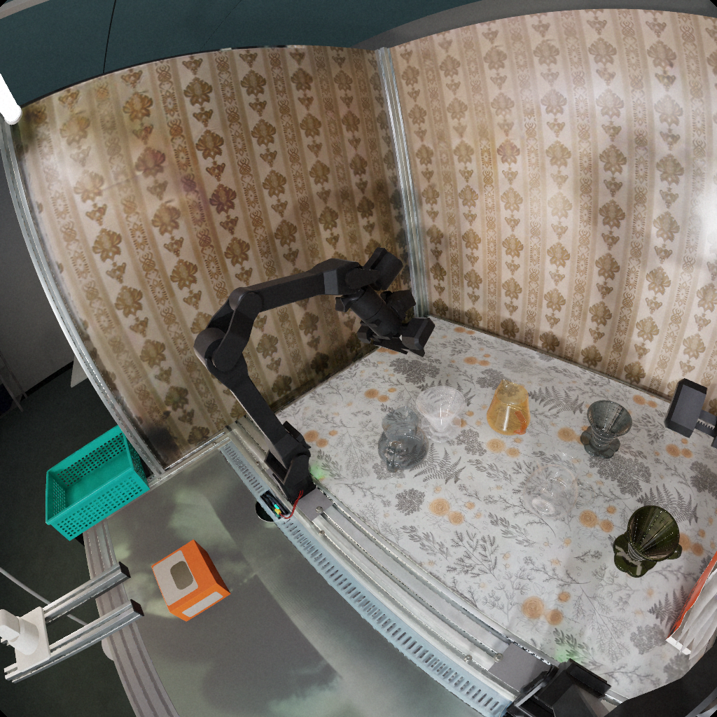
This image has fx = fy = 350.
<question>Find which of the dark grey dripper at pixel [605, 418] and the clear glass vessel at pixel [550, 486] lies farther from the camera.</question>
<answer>The dark grey dripper.</answer>
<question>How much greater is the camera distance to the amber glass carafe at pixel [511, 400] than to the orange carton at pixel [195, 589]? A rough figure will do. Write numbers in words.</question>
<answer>Thirty-one centimetres.</answer>
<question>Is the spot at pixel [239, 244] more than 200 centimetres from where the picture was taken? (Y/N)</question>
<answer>N.</answer>
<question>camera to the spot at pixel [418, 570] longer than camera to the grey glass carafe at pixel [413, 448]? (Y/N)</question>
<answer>N.</answer>
